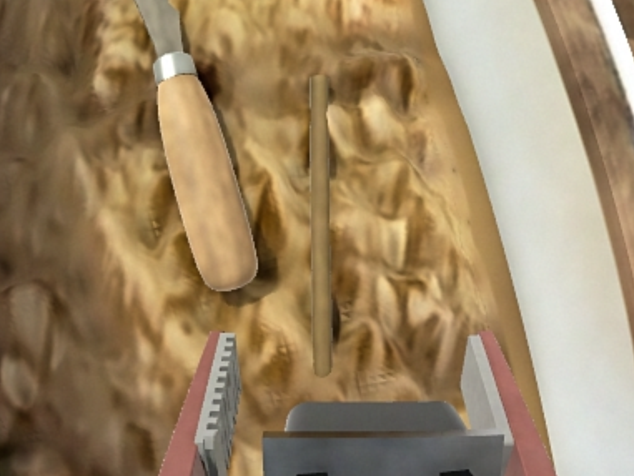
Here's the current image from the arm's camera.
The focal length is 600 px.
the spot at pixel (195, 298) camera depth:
21cm
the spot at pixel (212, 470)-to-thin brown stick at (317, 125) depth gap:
9cm
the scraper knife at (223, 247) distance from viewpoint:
19cm
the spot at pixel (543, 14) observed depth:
15cm
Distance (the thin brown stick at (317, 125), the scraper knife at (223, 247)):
6cm
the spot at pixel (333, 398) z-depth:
20cm
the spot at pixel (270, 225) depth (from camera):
21cm
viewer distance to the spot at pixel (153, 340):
20cm
